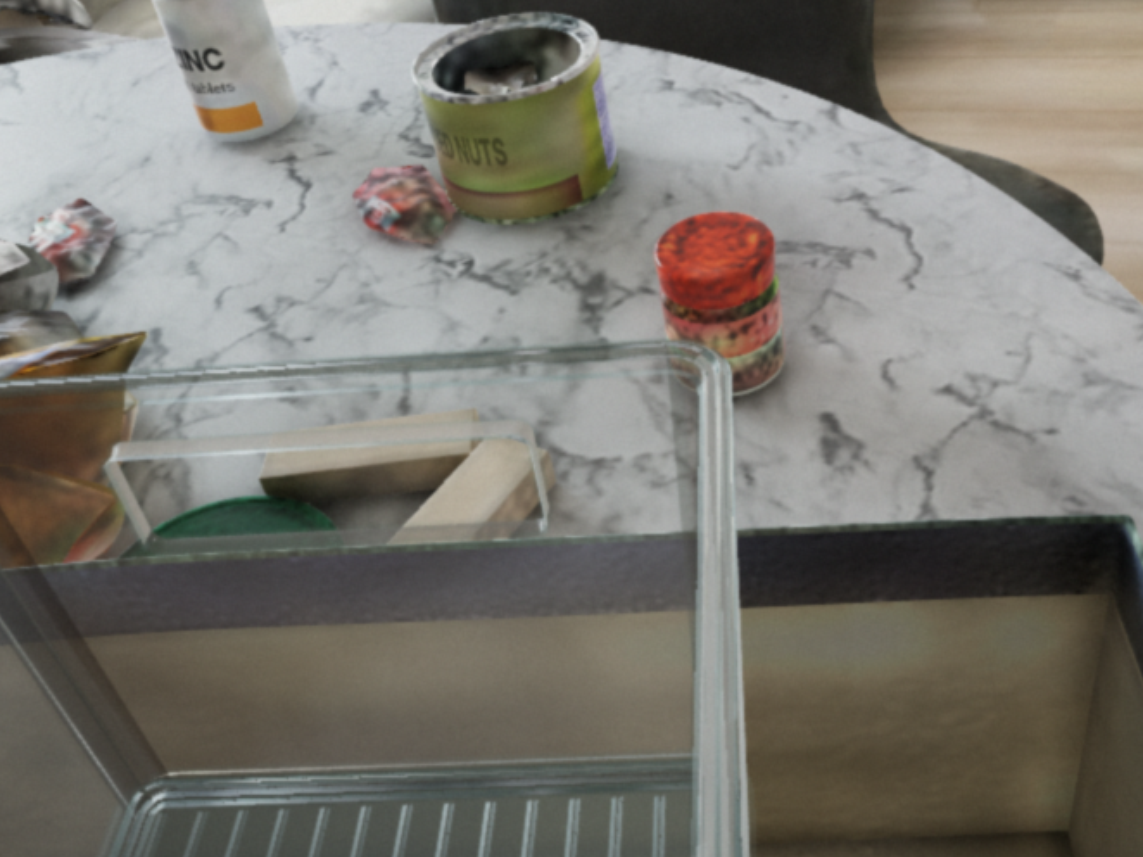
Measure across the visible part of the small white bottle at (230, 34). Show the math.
True size ≈ 5.3 cm
Edge pixels: (172, 54), (271, 20)
Size in pixels = √((271 - 172)² + (54 - 20)²) = 105 px
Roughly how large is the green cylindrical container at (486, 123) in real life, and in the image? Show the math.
True size ≈ 8.1 cm
Edge pixels: (430, 133), (607, 104)
Size in pixels = √((607 - 430)² + (133 - 104)²) = 179 px
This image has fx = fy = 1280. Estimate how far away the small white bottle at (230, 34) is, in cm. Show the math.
Distance = focal length × true size / size in pixels = 1280 × 5.3 / 105 = 64.6 cm
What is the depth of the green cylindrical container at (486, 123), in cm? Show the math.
Distance = focal length × true size / size in pixels = 1280 × 8.1 / 179 = 57.9 cm
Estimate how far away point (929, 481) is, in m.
0.43
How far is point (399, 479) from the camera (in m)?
0.45
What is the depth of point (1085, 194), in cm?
188.8
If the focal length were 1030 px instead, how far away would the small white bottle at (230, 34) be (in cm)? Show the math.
Distance = focal length × true size / size in pixels = 1030 × 5.3 / 105 = 52.0 cm
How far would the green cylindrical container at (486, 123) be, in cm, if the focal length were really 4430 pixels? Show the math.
Distance = focal length × true size / size in pixels = 4430 × 8.1 / 179 = 200.5 cm
